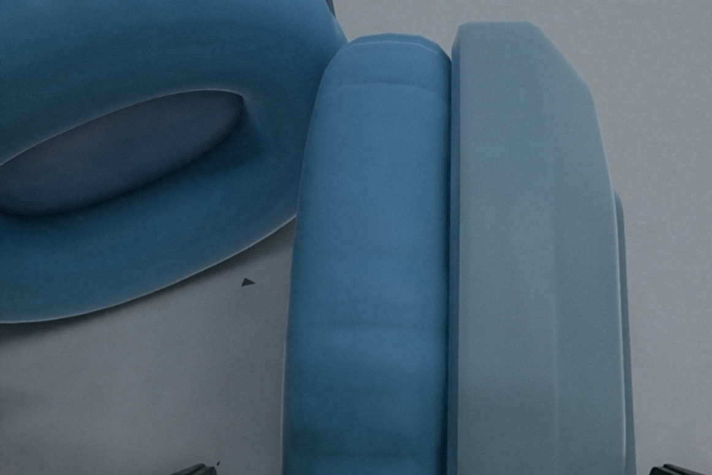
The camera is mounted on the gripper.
- the spot at (242,165) camera depth: 156 millimetres.
- the spot at (164,155) camera depth: 156 millimetres.
- the spot at (213,54) camera depth: 115 millimetres.
- sideways alignment to the spot at (242,165): 40 millimetres left.
